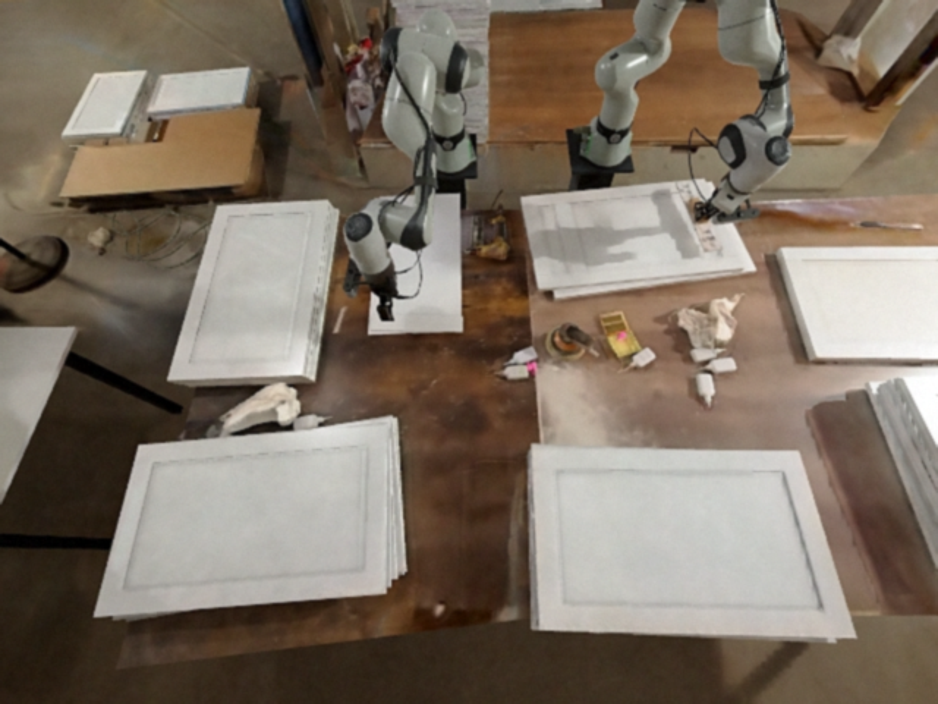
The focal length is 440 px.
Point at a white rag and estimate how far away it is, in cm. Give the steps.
Pixel: (266, 405)
Opposite edges: (228, 411), (298, 402)
Size in the image = sqrt((298 - 228)^2 + (411 - 402)^2) = 71 px
Actual size ≈ 19.1 cm
Distance from the camera = focal length * actual size / size in the image = 440 * 19.1 / 71 = 118.4 cm
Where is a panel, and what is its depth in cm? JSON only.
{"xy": [257, 321], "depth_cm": 131.6}
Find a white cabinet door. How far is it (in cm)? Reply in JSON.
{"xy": [638, 213], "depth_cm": 149.6}
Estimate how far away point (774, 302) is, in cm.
135.8
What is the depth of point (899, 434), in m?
1.119
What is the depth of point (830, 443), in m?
1.169
